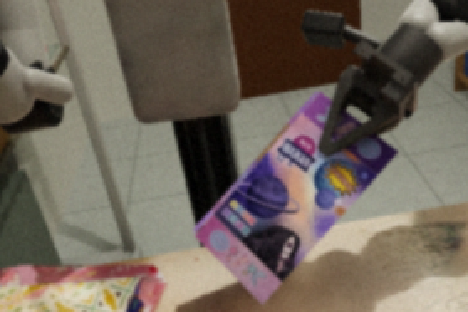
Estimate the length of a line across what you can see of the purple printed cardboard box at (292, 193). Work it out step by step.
True size: about 10.3 cm
Edge pixels: (255, 160), (330, 227)
Size in pixels = sqrt((330 - 255)^2 + (227 - 160)^2) = 101 px
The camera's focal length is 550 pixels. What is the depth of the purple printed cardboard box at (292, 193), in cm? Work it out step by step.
Depth = focal length * true size / size in pixels = 550 * 10.3 / 101 = 56.1 cm
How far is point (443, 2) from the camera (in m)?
0.545
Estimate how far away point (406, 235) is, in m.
0.675
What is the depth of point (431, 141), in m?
2.376
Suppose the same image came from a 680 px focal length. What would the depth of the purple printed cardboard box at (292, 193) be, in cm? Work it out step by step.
Depth = focal length * true size / size in pixels = 680 * 10.3 / 101 = 69.3 cm
